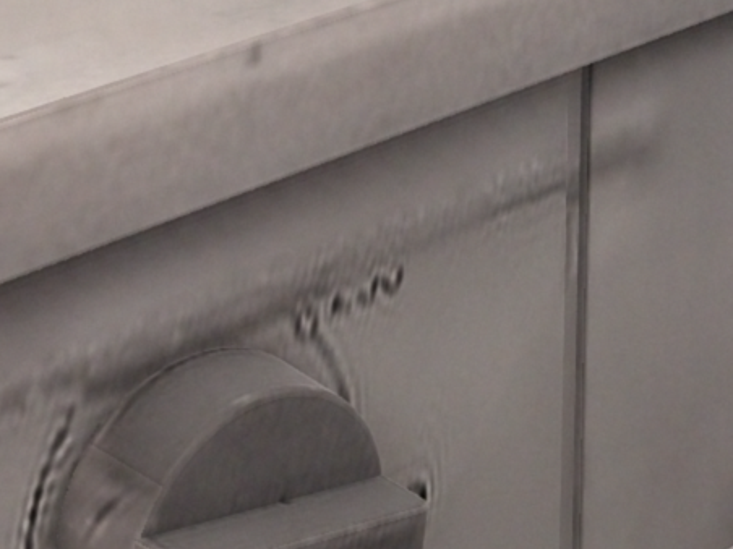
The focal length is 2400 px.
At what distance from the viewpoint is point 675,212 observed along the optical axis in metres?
0.350

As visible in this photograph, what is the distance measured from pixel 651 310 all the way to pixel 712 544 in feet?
0.169

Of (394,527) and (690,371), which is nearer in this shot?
(394,527)

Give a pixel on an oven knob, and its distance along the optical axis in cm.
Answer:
(229, 510), 28.4 cm

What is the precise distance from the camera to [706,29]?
0.341 m

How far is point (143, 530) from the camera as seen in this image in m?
0.276

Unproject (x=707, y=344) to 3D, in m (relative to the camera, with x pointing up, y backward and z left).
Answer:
(-0.011, -0.366, -0.052)

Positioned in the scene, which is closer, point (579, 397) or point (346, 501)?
point (346, 501)

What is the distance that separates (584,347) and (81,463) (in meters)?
0.091

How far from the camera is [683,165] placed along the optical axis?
1.140 ft

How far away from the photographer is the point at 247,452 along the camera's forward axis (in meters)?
0.283

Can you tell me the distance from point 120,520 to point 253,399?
2.1 centimetres

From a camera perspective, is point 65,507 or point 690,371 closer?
point 65,507

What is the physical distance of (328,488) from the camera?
0.968ft

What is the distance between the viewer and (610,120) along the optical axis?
1.091ft

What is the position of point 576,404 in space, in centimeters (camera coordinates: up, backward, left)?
(-1.9, -35.0, -3.1)

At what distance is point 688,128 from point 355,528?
0.092 metres

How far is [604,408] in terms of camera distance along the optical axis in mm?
353
